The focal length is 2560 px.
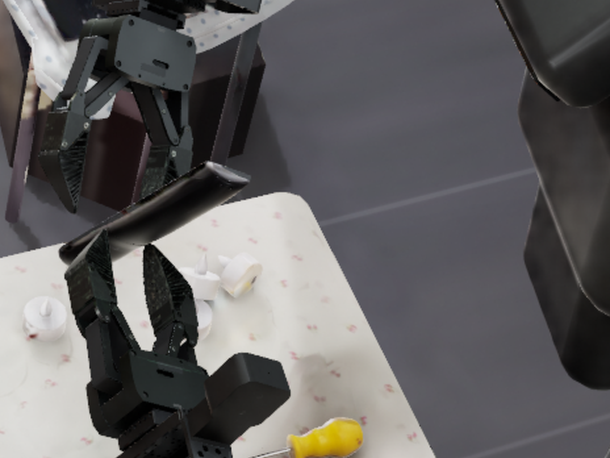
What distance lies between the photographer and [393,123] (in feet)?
13.03

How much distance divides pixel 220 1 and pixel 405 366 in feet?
5.60

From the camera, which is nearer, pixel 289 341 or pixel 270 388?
pixel 270 388

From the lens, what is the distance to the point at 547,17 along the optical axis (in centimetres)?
190.0

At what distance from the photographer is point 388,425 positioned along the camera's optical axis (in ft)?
7.11

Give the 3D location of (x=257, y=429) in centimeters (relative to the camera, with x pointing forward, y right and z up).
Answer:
(214.0, -4.0, -16.8)

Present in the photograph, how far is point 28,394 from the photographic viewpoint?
212.3 cm

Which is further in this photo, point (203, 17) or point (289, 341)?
point (203, 17)

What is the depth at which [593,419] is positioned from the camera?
12.038ft

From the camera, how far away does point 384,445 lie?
7.062 feet

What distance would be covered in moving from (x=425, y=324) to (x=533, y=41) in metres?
1.84

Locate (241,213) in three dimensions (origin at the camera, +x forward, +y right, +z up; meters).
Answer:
(2.293, -0.057, 0.014)

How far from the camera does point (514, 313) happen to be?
3.77 meters

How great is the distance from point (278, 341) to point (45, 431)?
0.23 m

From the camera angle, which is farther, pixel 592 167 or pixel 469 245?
pixel 469 245

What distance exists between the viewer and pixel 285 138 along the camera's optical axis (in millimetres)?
3906

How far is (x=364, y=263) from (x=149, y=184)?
67.70 inches
